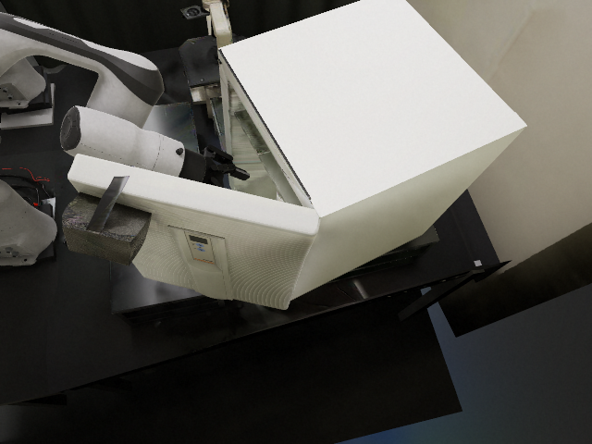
[request] Tell me whether the dark grey foam block at 116,239 is closer to the camera than the spot at pixel 414,345. Yes or no?
[reply] Yes.
[request] Tell me whether the spot at pixel 36,87 is closer to the camera than the white boxy appliance at 367,79. Yes or no?
[reply] No.
[request] Tell me whether the spot at pixel 437,129 is closer to the camera than the spot at pixel 419,400. Yes or no?
[reply] Yes.
[request] Tell me whether the spot at pixel 22,19 is closer to the camera than the spot at pixel 484,263. Yes or no?
[reply] Yes.
[request] I want to know how far the white boxy appliance at 367,79 is from the dark grey foam block at 116,239. Give it in m. A rough figure will do.
[reply] 0.5 m.
[request] What depth does the camera see the spot at pixel 131,16 at, in m? A rough figure will do.
[reply] 2.1 m.
[request] Determine the distance from the spot at pixel 131,16 to the spot at pixel 36,87. Give it in m. A rough figure will do.
[reply] 0.9 m.
